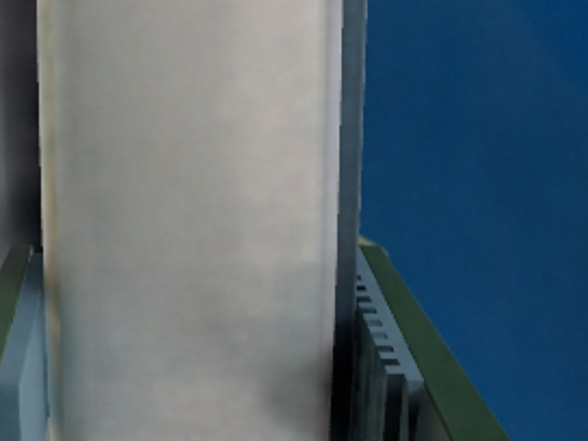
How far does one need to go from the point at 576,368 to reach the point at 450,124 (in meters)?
0.081

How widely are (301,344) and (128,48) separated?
0.046 m

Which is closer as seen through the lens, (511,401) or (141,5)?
(141,5)

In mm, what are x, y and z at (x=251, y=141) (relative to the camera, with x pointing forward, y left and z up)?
(155, 6, 10)

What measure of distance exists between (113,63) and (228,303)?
36mm

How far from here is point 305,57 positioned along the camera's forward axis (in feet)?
0.498

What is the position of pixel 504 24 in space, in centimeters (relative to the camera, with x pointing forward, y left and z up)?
(32.2, -5.6, 5.3)

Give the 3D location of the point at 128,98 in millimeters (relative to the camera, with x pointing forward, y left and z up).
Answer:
(155, 22, 16)

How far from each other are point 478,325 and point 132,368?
197 millimetres

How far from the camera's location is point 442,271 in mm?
341

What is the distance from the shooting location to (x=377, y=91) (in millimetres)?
327

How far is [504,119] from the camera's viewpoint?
329mm

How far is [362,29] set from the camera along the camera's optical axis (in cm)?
15.5

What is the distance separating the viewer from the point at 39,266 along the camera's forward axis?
174mm

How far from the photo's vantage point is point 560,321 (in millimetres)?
346

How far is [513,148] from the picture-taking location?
1.088 ft

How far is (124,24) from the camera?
0.153 meters

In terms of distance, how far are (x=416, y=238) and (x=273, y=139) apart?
0.189 m

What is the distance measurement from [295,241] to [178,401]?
0.029 m

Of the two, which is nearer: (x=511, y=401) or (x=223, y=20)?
(x=223, y=20)
